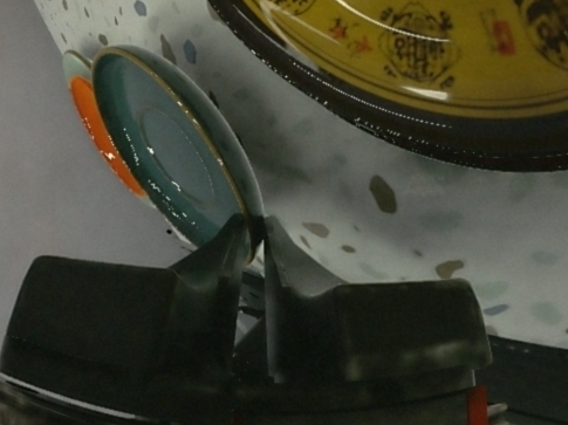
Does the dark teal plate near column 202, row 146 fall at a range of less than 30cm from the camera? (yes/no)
Yes.
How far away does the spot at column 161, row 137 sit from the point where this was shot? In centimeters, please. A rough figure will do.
17cm.
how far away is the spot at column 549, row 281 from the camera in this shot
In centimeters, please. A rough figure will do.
10cm.
